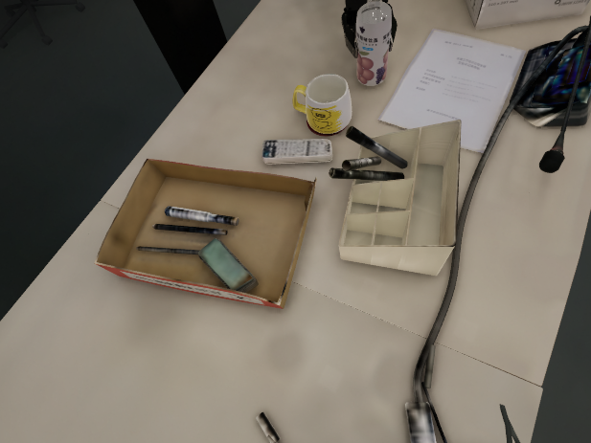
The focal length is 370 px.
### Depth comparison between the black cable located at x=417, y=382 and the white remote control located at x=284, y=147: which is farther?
white remote control

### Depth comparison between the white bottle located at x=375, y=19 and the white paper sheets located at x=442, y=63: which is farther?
white paper sheets

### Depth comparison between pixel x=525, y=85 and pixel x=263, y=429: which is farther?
pixel x=525, y=85

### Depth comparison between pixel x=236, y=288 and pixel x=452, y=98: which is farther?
pixel x=452, y=98

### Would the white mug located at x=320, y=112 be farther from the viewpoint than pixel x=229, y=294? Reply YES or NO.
YES.

